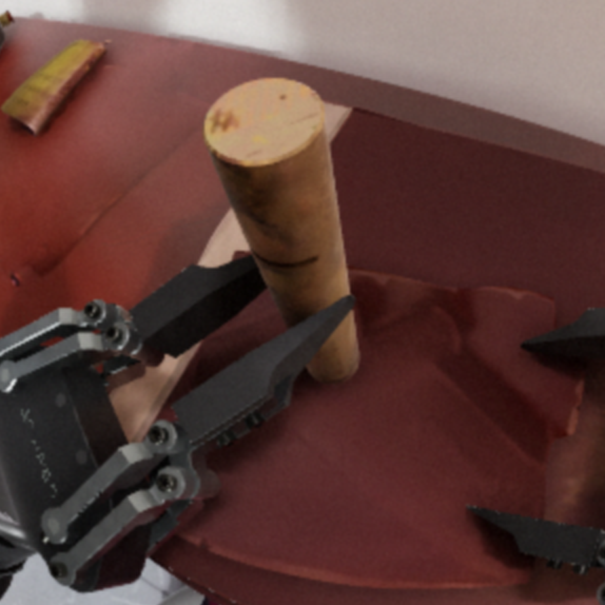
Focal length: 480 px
The distance separating the light wooden dowel at (260, 176) and the point at (129, 209) is roughly nine inches.
A straight line from the curled yellow sandpaper at (41, 108) to the point at (95, 416) would be eleven inches long.
In terms of distance to the camera, between the curled yellow sandpaper at (41, 108) and the light wooden dowel at (260, 176) the larger belongs to the curled yellow sandpaper.
Depth comparison of the point at (79, 587) and the point at (304, 584): the farther is the point at (304, 584).
From the lens, the point at (150, 36) is about fourteen inches away.
The distance of the point at (129, 369) from the point at (334, 513) is about four inches.
From the look of it, the point at (129, 369) is six inches from the camera.
Between the point at (95, 416) and the point at (129, 209), the one more in the foreground is the point at (95, 416).
